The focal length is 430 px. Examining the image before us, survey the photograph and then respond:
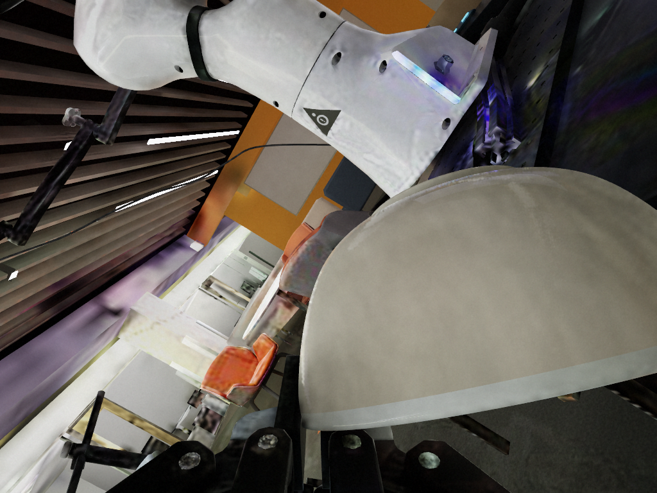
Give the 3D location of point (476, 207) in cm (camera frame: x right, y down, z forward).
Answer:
(3.5, -0.9, 10.3)

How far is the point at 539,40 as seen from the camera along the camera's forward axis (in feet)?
1.434

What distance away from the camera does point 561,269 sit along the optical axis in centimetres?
8.8

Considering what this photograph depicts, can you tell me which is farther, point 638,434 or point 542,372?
point 638,434

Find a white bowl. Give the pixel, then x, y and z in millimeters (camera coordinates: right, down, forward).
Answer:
(427, 335), at (21, 19, 91)

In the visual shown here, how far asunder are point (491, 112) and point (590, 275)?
319mm

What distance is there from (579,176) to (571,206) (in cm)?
1.8

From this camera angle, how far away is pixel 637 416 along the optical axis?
39.26 inches

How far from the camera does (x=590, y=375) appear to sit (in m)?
0.078

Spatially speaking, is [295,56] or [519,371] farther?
[295,56]

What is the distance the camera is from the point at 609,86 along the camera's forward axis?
11.01 inches

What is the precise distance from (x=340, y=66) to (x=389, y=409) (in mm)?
370

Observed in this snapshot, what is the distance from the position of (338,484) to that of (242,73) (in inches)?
16.00

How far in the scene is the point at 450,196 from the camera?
0.360 feet

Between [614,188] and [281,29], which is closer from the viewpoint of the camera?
[614,188]

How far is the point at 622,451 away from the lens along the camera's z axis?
0.984m

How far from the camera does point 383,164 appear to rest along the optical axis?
1.412 feet

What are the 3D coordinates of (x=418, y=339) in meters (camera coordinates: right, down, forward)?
(0.019, 0.020, 0.092)
